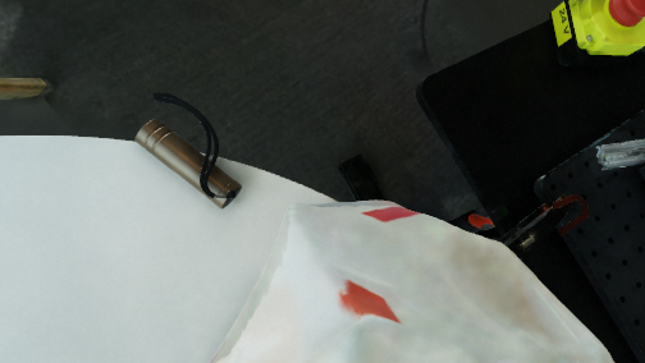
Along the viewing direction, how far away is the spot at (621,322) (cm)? 38.8 cm.
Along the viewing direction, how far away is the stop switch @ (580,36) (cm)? 41.4 cm.
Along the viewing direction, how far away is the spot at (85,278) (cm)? 36.0 cm.
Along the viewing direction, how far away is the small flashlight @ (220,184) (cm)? 35.8 cm.
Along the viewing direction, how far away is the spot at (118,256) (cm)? 36.5 cm.
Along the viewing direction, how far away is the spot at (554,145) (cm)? 43.4 cm.
